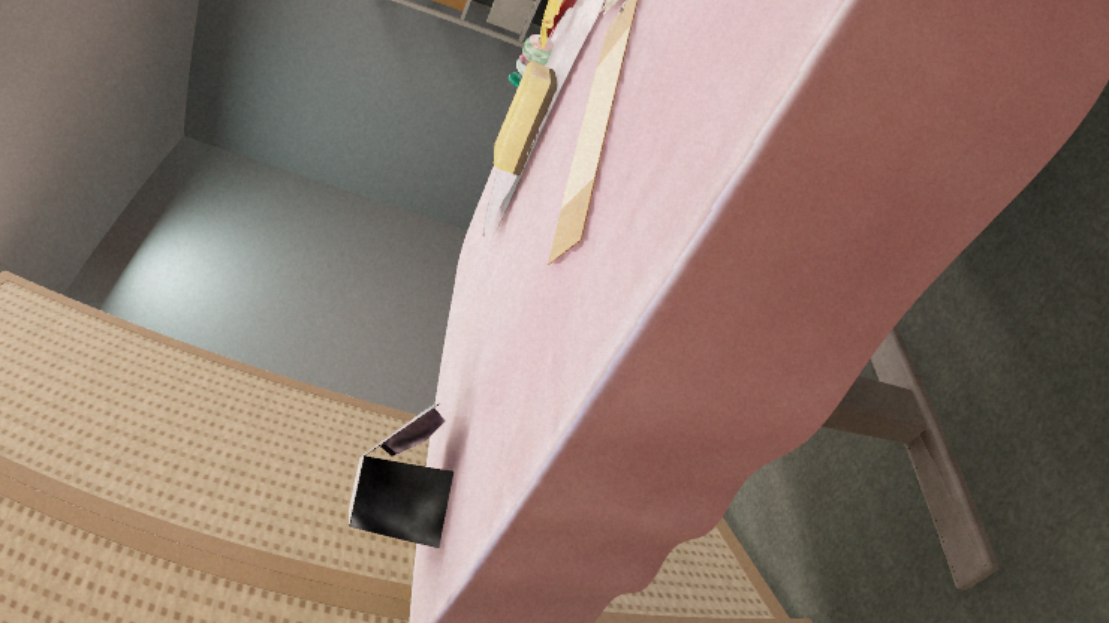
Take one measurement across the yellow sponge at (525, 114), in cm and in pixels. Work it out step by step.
Physical size: about 12.1 cm
Endpoints: (503, 170), (546, 66)
Size in pixels = sqrt((546 - 503)^2 + (170 - 66)^2) = 113 px
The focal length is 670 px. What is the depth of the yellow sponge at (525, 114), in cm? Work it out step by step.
Distance = focal length * physical size / size in pixels = 670 * 12.1 / 113 = 71.7 cm
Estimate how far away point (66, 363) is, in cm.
86.2
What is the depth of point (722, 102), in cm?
28.2
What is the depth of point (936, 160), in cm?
25.9
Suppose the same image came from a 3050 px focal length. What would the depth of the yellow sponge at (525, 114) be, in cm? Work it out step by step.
Distance = focal length * physical size / size in pixels = 3050 * 12.1 / 113 = 326.6 cm
